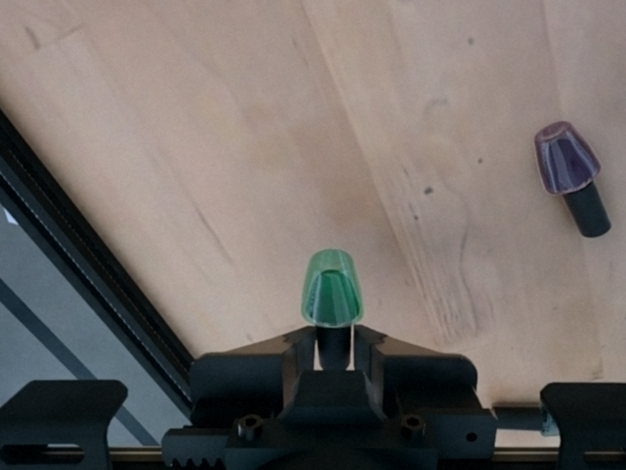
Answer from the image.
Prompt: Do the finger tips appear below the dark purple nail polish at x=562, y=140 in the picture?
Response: yes

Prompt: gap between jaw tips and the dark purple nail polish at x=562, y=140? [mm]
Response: 134 mm

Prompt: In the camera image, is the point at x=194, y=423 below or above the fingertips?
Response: below

